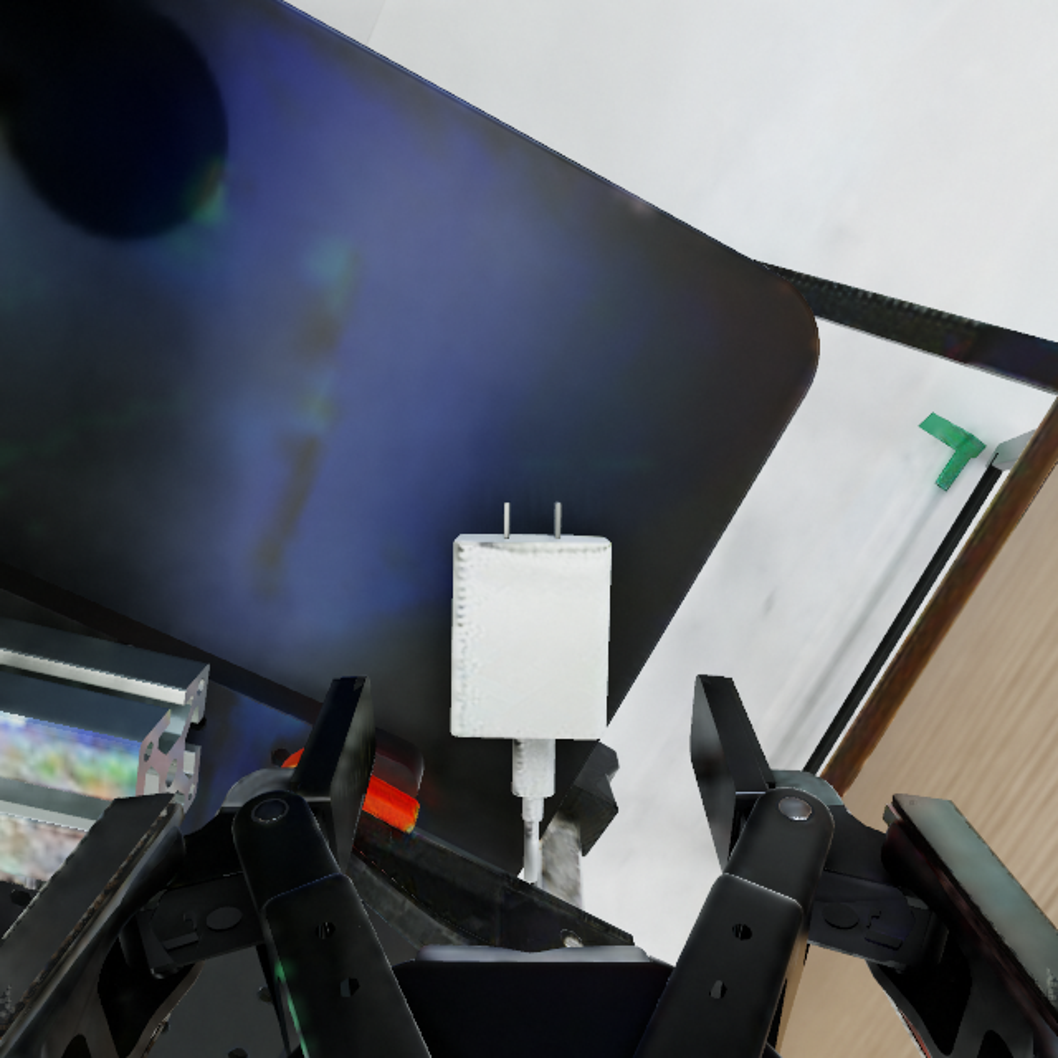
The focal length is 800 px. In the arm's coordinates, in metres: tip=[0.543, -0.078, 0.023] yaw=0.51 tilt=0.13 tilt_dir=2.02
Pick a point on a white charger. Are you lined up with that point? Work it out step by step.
White charger: at (506, 610)
Spot straight below the gripper: (530, 669)
Error right in the image: about -0.005 m
Error up in the image: about 0.013 m
Image right, in the arm's axes = (cos(yaw), sin(yaw)) = (cos(0.51), sin(0.51)) = (0.873, 0.488)
Image up, in the arm's axes = (-sin(yaw), cos(yaw)) = (-0.488, 0.873)
Move = error right * image right + error up * image up = -0.005 * (0.873, 0.488) + 0.013 * (-0.488, 0.873) = (-0.011, 0.009) m
Goal = tip + move = (0.543, -0.078) + (-0.011, 0.009) = (0.532, -0.069) m
Distance to move = sqrt((-0.011)^2 + 0.009^2) = 0.014 m
Lined up (within 0.02 m)? 0.014 < 0.02, so yes
